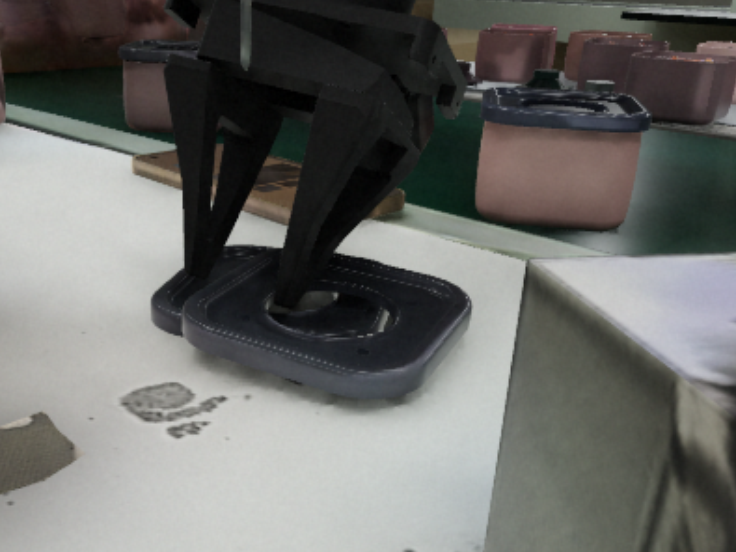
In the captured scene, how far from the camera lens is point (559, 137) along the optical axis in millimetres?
461

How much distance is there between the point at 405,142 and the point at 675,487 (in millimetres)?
211

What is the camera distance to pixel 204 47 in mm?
289

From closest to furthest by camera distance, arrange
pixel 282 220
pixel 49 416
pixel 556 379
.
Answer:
1. pixel 556 379
2. pixel 49 416
3. pixel 282 220

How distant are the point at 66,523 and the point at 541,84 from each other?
0.846m

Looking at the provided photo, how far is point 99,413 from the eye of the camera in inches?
9.60

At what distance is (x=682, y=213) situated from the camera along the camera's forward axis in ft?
1.740

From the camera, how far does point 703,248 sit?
0.464 metres

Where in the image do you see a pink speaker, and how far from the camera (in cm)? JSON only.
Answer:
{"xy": [582, 150], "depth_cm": 46.1}

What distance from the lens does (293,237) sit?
289 millimetres

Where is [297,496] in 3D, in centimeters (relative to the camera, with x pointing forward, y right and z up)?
(21.3, -1.8, -5.7)

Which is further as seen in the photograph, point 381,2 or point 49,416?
point 381,2

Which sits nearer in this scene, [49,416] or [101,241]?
[49,416]

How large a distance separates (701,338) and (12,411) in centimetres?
19.7

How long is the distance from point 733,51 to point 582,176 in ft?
1.795

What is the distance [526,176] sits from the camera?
18.48 inches

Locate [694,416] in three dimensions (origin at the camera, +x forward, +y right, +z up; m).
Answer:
(0.108, 0.040, -0.018)

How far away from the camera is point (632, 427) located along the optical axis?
0.121 m
